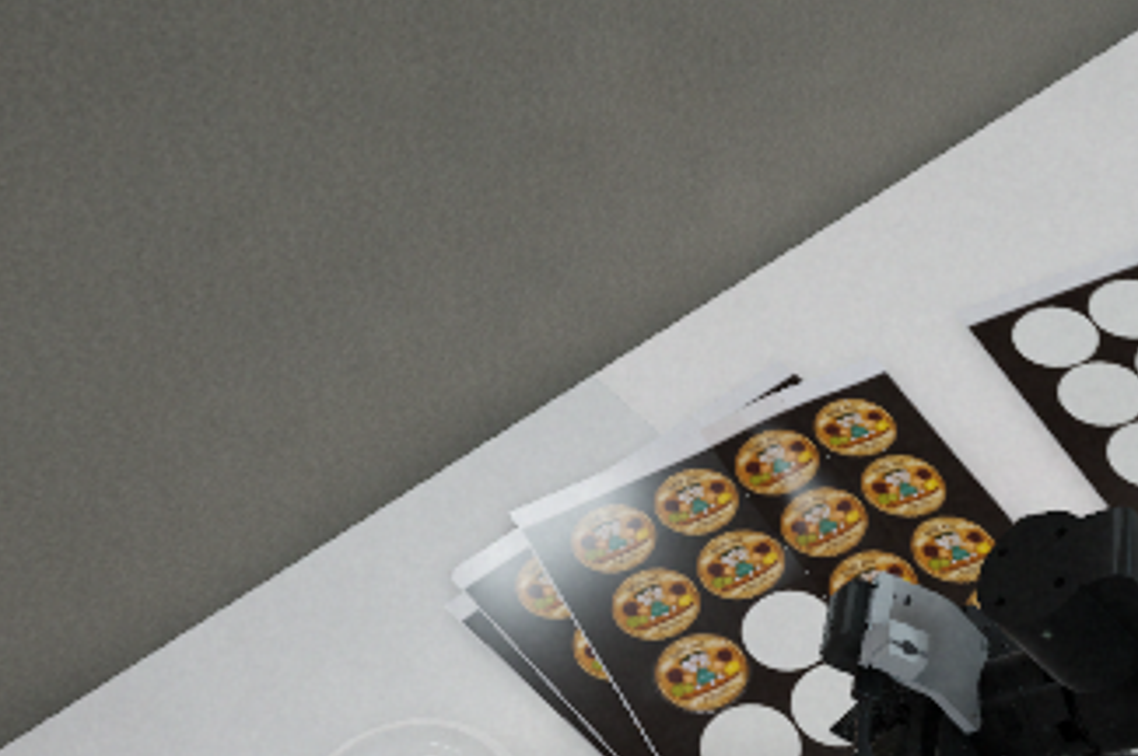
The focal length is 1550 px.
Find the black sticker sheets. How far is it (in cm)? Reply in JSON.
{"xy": [554, 645], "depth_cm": 103.4}
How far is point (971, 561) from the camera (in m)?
1.06
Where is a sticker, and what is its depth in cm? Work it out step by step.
Location: (681, 673)
Edges: (651, 673), (748, 673)
Size in pixels = 748 − 651 = 97 px
Physical size ≈ 6.4 cm
Depth = focal length × physical size / size in pixels = 1550 × 6.4 / 97 = 102.3 cm
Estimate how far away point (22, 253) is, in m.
0.80
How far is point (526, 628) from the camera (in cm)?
104.4
